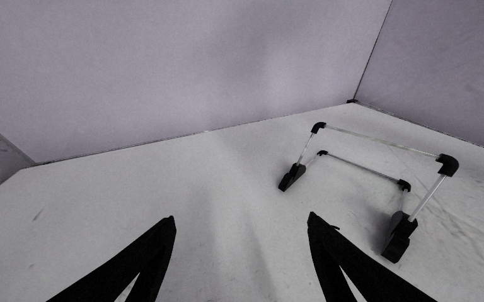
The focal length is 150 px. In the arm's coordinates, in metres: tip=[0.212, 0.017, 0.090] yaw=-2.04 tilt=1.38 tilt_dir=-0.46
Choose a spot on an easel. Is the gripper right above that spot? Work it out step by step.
Easel: pixel (395, 248)
Going straight down, the gripper lands at: (246, 280)
Gap right in the image ~ 0.181 m
Gap up in the image ~ 0.023 m
Image right, in the arm's axes = (cos(yaw), sin(yaw)) = (cos(-2.04), sin(-2.04)) = (-0.452, -0.892)
Image up, in the arm's axes = (-sin(yaw), cos(yaw)) = (0.892, -0.452)
Move = gap right * image right + gap up * image up = 0.181 * (-0.452, -0.892) + 0.023 * (0.892, -0.452) = (-0.061, -0.172) m
Goal = tip + move = (0.212, 0.017) + (-0.061, -0.172) = (0.151, -0.155) m
Distance to move = sqrt((-0.061)**2 + (-0.172)**2) = 0.182 m
Lined up (within 0.02 m)? 0.182 >= 0.02, so no
